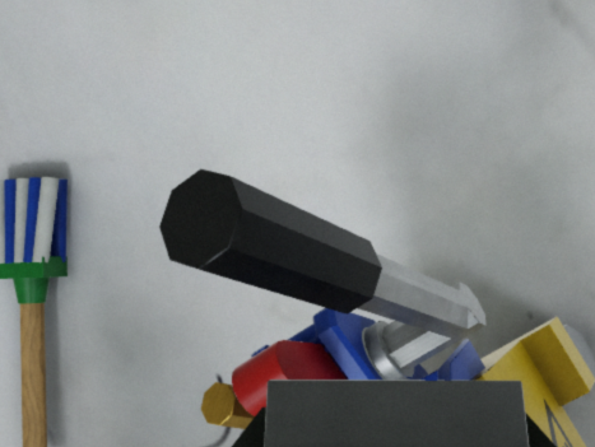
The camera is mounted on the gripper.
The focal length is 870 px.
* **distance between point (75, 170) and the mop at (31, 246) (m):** 0.05
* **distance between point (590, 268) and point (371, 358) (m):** 0.15
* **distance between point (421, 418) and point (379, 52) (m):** 0.33
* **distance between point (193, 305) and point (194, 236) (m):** 0.30
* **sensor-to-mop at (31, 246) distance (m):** 0.47
